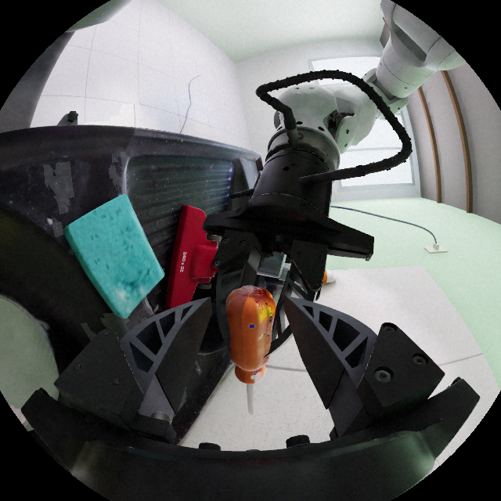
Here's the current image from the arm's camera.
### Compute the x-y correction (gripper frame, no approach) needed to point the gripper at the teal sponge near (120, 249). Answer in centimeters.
14.9 cm to the left, then 1.9 cm up

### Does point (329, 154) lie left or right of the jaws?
right

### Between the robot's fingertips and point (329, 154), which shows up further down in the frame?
the robot's fingertips

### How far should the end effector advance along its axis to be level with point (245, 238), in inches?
1.6 in

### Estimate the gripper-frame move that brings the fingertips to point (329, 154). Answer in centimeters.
7.6 cm to the right, then 11.4 cm up, then 6.8 cm forward

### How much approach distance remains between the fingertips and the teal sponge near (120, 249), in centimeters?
9.3 cm

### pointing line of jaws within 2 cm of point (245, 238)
no

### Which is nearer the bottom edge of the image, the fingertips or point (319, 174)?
the fingertips

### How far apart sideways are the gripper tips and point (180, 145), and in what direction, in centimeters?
12.0 cm to the left

